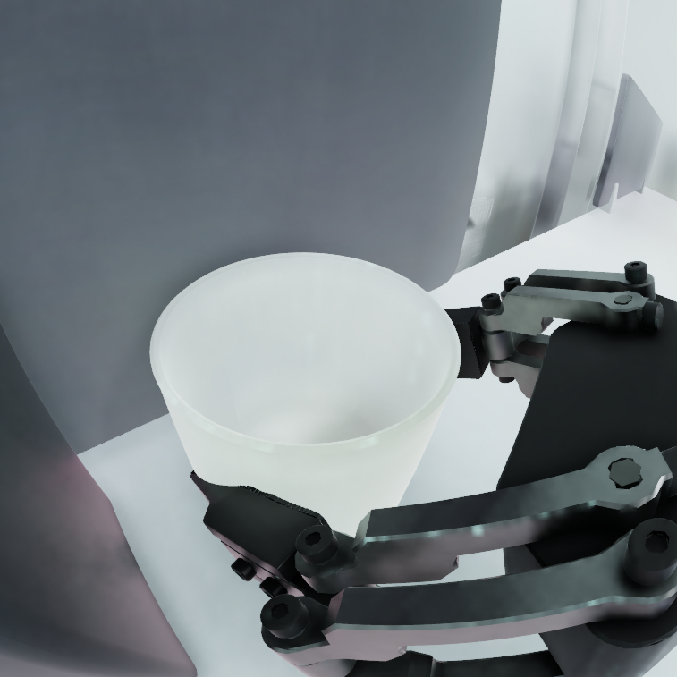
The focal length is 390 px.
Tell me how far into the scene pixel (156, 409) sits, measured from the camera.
15.0 cm

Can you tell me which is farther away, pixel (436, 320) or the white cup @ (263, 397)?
The white cup @ (263, 397)

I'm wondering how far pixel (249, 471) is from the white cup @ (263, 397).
8.7 cm

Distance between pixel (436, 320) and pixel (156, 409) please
11.9 cm

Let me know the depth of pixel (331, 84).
12.1 cm

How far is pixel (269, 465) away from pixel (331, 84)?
12.9 cm

